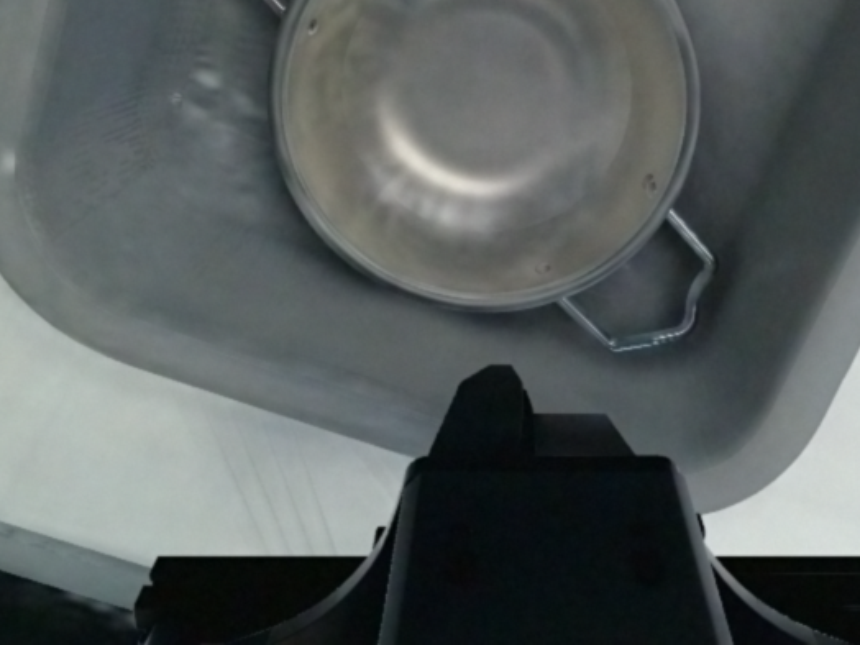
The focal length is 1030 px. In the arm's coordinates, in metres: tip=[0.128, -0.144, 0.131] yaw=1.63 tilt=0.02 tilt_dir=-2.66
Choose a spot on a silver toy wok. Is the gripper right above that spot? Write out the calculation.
Silver toy wok: at (507, 53)
Where the gripper would land: (525, 241)
Gap right in the image ~ -0.004 m
Gap up in the image ~ 0.046 m
Image right, in the arm's axes = (cos(yaw), sin(yaw)) = (cos(1.63), sin(1.63)) = (-0.059, 0.998)
Image up, in the arm's axes = (-sin(yaw), cos(yaw)) = (-0.998, -0.059)
Move = gap right * image right + gap up * image up = -0.004 * (-0.059, 0.998) + 0.046 * (-0.998, -0.059) = (-0.046, -0.007) m
Goal = tip + move = (0.128, -0.144) + (-0.046, -0.007) = (0.082, -0.151) m
Length of the move = sqrt((-0.046)**2 + (-0.007)**2) = 0.047 m
Lined up (within 0.02 m)? 0.047 >= 0.02, so no
